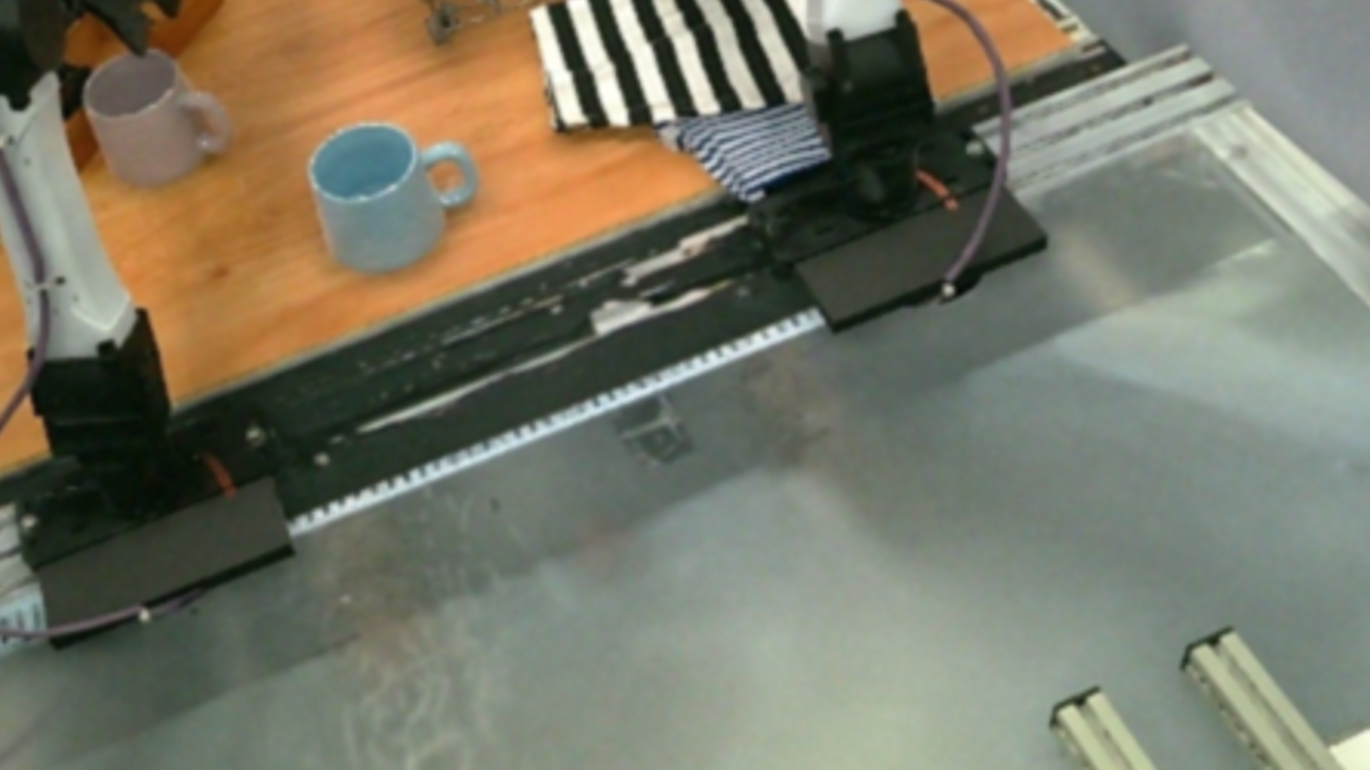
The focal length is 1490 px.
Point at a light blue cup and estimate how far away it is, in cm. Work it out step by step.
Position in the image: (383, 214)
Endpoints: (317, 214), (477, 168)
Apparent span = sqrt((477 - 317)^2 + (214 - 168)^2) = 166 px
Real span: about 13.6 cm
Depth = focal length * real span / apparent span = 1490 * 13.6 / 166 = 122.1 cm
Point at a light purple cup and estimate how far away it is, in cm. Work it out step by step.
Position in the image: (155, 124)
Endpoints: (98, 143), (199, 92)
Apparent span = sqrt((199 - 98)^2 + (143 - 92)^2) = 113 px
Real span: about 10.4 cm
Depth = focal length * real span / apparent span = 1490 * 10.4 / 113 = 137.1 cm
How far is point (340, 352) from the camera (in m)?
1.210
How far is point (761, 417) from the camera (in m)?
1.081
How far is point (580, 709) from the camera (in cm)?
95.8
